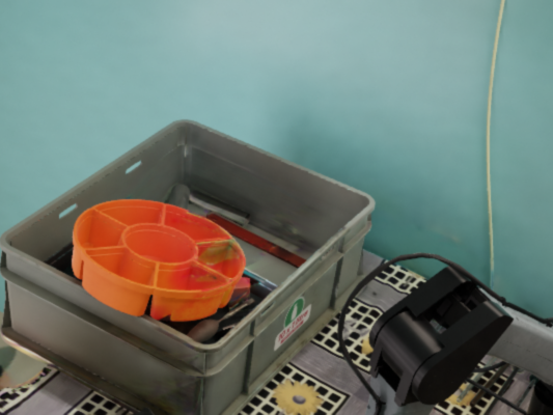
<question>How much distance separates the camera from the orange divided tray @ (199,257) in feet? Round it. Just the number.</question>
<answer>6</answer>
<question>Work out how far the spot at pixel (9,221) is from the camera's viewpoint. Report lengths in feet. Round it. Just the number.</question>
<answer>9</answer>
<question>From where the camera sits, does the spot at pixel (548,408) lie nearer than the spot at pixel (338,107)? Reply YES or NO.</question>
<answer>YES</answer>
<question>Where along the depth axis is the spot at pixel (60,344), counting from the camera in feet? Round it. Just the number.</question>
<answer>6</answer>
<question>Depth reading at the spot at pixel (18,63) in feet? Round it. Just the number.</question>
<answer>8</answer>
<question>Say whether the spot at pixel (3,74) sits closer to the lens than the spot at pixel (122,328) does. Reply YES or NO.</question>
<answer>NO</answer>
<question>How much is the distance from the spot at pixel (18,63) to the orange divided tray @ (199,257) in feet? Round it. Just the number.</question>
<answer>3</answer>
